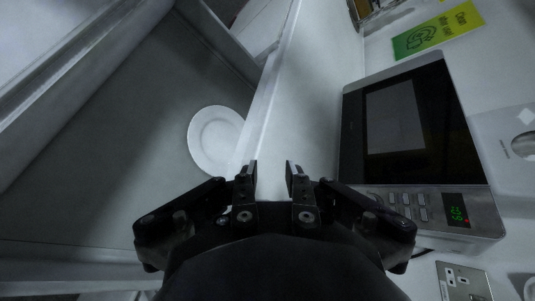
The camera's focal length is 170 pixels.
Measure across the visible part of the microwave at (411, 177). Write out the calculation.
Physical size ≈ 47.8 cm
Edges: (374, 73), (438, 250)
Size in the image = sqrt((438 - 374)^2 + (250 - 73)^2) = 188 px
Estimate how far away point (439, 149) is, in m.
0.322
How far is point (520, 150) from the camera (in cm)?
37.2
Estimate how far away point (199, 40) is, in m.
0.433
